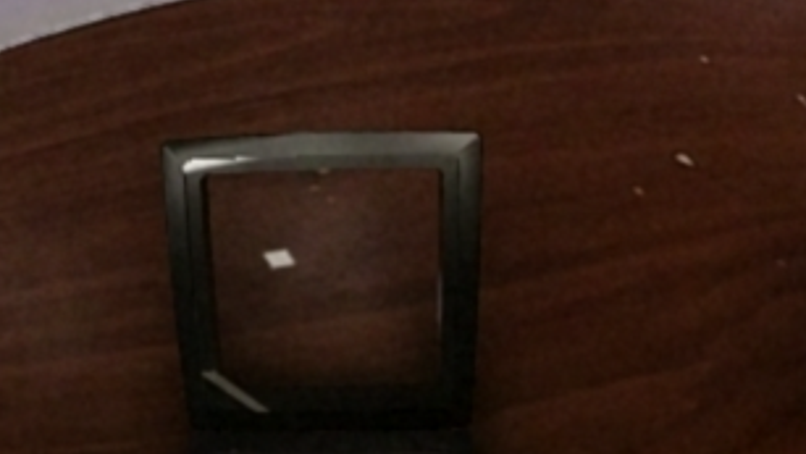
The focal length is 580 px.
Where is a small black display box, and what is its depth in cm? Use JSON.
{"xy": [374, 287], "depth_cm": 12.6}
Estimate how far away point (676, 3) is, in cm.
26.1
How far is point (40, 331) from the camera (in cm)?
16.1
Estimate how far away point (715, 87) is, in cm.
22.1
